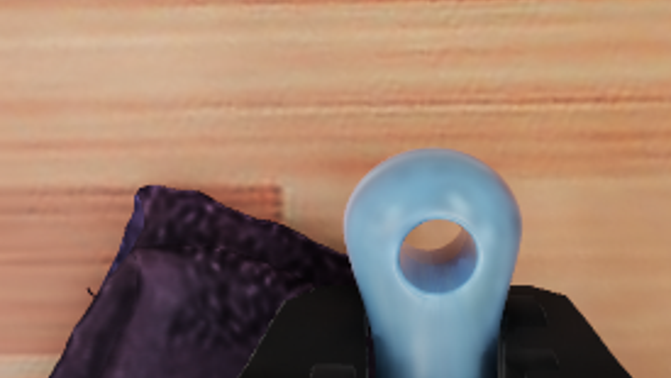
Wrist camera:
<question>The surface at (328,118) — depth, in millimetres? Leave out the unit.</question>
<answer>226</answer>
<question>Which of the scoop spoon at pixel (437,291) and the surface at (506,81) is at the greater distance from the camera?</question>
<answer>surface at (506,81)</answer>
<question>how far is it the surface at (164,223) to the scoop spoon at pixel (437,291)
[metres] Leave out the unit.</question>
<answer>0.064</answer>
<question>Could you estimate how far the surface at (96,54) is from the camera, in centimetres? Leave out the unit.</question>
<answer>22.4</answer>
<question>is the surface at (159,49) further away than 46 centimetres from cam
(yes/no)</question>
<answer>No.</answer>
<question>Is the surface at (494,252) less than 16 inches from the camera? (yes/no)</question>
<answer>Yes.</answer>
